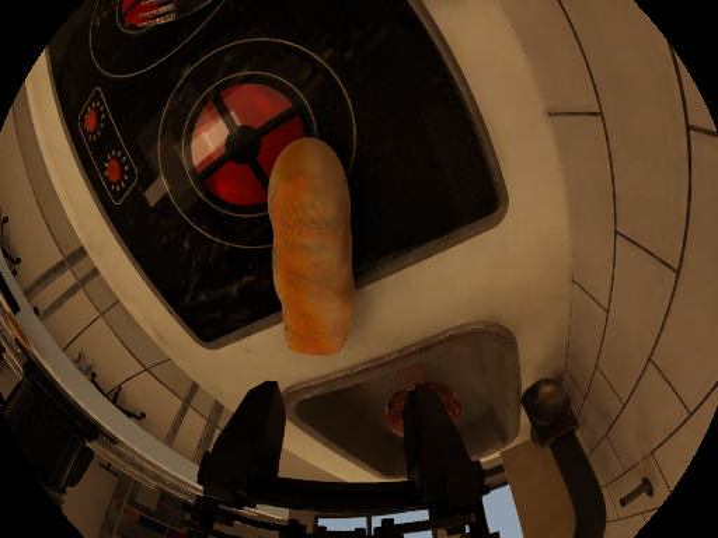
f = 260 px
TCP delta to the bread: 0.5 cm left, 7.7 cm up, 1.7 cm forward
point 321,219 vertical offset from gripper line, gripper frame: 7.2 cm up
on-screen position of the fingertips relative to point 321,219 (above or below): below
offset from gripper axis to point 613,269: 12.6 cm right, 5.7 cm up
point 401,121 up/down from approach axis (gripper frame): 10.4 cm up
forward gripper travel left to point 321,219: 1.6 cm
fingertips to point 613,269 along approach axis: 0.9 cm
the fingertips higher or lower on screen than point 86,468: higher
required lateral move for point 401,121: right
